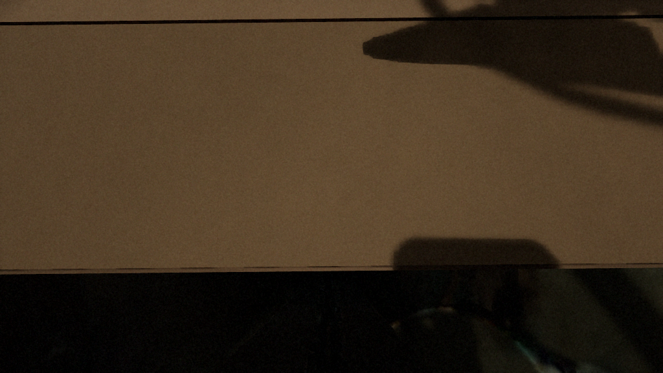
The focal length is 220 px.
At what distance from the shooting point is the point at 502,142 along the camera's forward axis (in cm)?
6.3

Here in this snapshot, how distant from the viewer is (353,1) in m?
0.071

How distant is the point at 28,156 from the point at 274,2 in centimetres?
8.4

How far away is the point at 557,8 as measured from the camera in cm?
7.0

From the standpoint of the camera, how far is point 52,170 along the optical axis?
6.2 centimetres

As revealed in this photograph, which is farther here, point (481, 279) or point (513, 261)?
point (481, 279)

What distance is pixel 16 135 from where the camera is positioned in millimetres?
64

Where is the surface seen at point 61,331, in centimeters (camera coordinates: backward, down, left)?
(-26.0, 16.8, 31.2)

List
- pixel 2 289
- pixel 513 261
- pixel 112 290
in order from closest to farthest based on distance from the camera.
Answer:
pixel 513 261 < pixel 2 289 < pixel 112 290

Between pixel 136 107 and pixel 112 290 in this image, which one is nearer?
pixel 136 107

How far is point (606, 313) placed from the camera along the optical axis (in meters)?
0.296

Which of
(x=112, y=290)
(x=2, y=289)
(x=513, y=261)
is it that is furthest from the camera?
(x=112, y=290)

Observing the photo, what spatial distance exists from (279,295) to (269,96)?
296mm

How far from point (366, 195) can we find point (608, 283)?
18.00 inches

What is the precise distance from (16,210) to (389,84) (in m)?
0.109

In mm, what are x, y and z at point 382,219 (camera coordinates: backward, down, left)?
(-60, 9, -14)

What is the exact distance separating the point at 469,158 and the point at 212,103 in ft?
0.246

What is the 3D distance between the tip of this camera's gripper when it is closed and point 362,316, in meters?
0.046

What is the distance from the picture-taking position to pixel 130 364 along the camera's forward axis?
0.283 meters

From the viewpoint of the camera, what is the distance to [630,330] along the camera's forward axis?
29.1 centimetres

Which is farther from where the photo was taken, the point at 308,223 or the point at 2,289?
the point at 2,289

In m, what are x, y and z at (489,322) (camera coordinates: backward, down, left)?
(-0.294, 0.177, -0.207)

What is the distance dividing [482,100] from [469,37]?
0.069ft

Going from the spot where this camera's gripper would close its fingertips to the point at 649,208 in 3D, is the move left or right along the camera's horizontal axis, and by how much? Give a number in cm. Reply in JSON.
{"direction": "right", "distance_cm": 8.6}

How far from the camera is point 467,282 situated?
304mm

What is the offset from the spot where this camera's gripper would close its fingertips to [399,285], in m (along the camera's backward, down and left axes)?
(-0.206, 0.099, -0.093)

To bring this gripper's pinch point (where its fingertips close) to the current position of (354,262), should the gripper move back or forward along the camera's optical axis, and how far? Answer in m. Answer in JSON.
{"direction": "back", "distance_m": 0.038}
